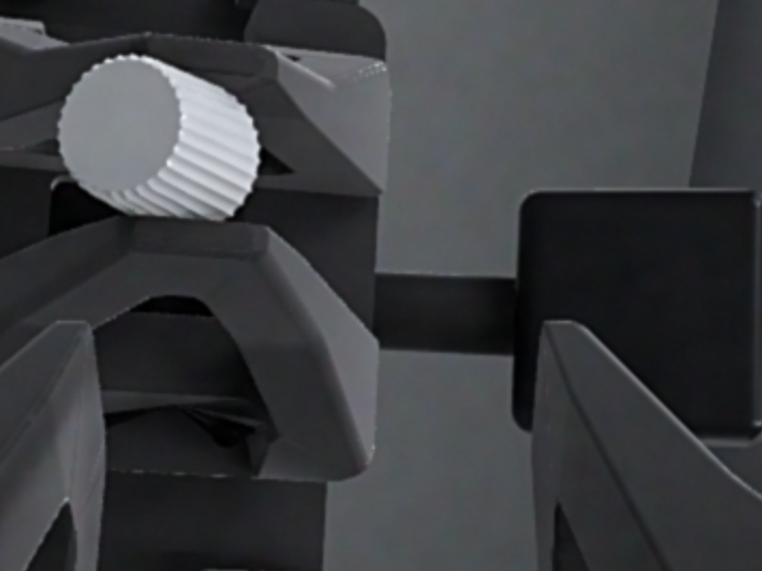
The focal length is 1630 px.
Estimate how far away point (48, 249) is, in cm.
17.6
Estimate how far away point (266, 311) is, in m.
0.180
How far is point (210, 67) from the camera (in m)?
0.164
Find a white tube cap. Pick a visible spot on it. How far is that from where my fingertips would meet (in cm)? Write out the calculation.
Where the fingertips would meet: at (317, 383), depth ~ 13.1 cm
White tube cap: at (191, 159), depth ~ 15.6 cm
Ahead = object depth - fingertip depth = 15.6 - 13.1 = 2.5 cm
Right of the fingertips ~ -1.3 cm
Down from the fingertips ~ -2.0 cm
Distance = sqrt(ahead**2 + right**2 + down**2) = sqrt(2.5**2 + (-1.3)**2 + (-2.0)**2) = 3.5 cm
